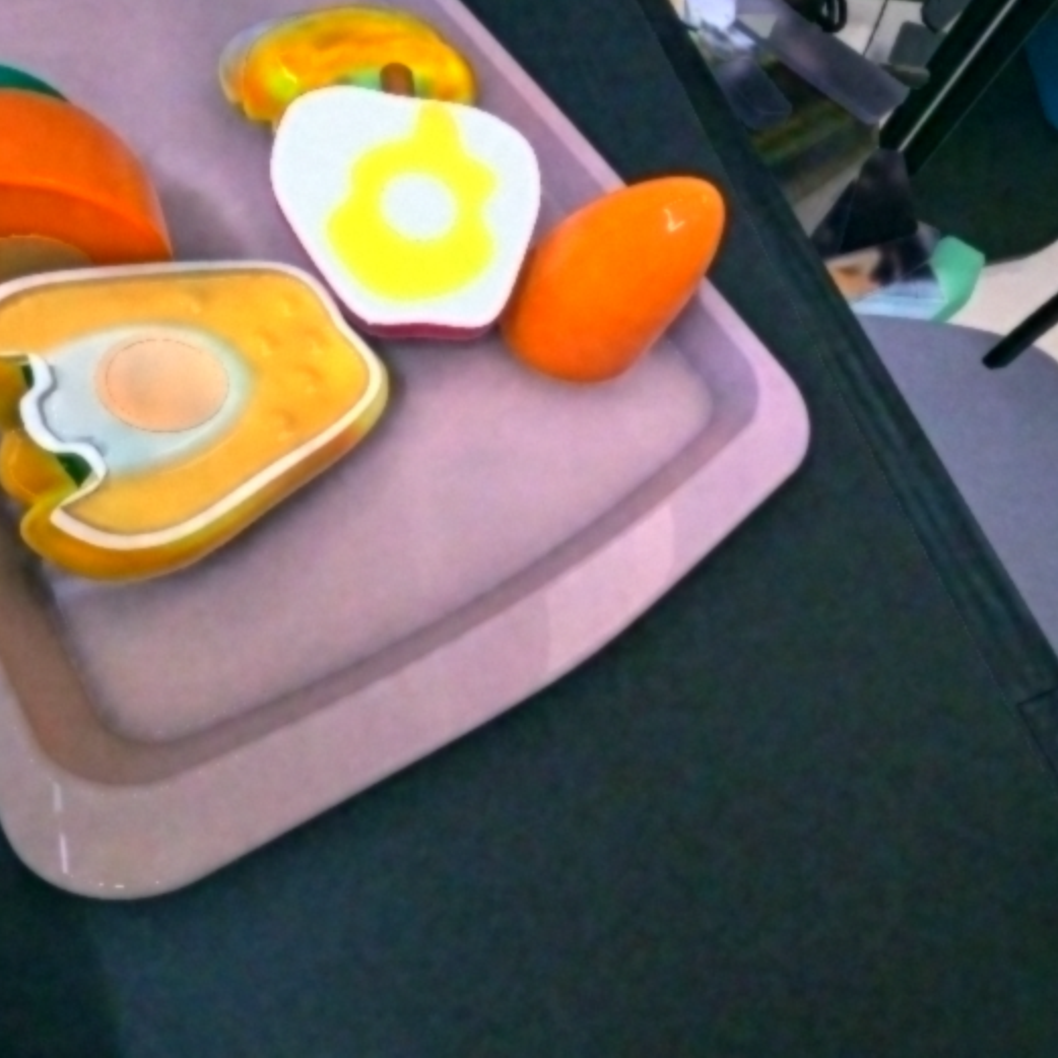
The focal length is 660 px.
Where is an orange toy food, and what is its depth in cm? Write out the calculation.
Pixel: (169, 403)
Endpoints: (121, 266), (238, 531)
Apparent size = √((238 − 121)² + (531 − 266)²) = 290 px
Physical size ≈ 4.7 cm
Distance from the camera = focal length × physical size / apparent size = 660 × 4.7 / 290 = 10.7 cm
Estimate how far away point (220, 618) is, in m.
0.11
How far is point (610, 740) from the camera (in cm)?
11.3
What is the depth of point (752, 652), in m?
0.12
